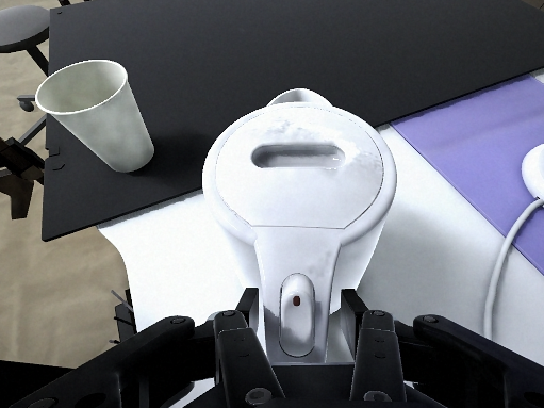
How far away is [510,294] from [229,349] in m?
0.319

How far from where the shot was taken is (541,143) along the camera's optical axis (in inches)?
14.73

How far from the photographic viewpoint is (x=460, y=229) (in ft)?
1.051

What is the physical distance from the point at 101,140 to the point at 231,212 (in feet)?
0.804

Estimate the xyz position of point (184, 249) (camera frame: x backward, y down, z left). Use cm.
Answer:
(-33.7, 5.1, 9.7)

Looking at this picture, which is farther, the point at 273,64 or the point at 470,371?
the point at 273,64

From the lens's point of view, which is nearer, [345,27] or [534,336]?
[534,336]

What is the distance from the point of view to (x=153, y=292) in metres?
0.313

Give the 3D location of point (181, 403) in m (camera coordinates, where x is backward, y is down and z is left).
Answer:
(-0.258, 0.170, 0.077)

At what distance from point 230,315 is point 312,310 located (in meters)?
0.041

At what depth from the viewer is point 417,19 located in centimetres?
54.6

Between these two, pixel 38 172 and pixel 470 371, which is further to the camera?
pixel 38 172

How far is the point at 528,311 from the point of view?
0.269m

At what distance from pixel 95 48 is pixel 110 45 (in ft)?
0.087

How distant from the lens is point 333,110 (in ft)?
0.687

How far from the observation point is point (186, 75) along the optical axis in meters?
0.502

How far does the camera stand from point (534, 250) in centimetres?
29.7

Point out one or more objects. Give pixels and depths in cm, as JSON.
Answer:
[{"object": "white electric kettle", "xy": [278, 234], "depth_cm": 15.9}, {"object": "kettle cable", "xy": [490, 306], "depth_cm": 26.2}, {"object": "purple mat", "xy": [493, 136], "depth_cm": 38.7}, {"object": "paper cup", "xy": [104, 114], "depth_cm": 31.3}]
